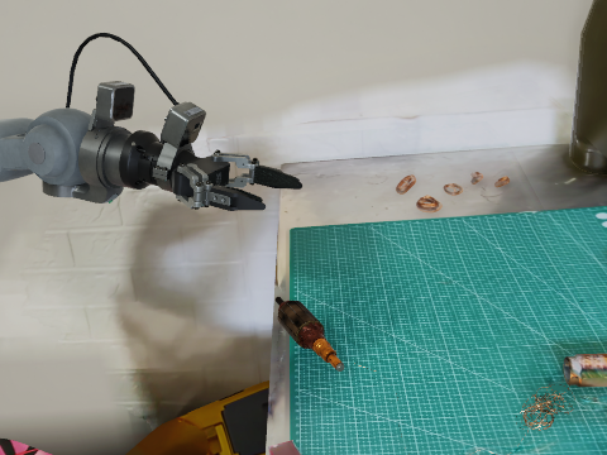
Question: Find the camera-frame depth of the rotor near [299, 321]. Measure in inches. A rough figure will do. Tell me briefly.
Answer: 32 inches.

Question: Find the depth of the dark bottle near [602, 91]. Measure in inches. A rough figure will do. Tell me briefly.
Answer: 43 inches.

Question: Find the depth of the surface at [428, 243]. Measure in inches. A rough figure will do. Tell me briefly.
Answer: 40 inches.

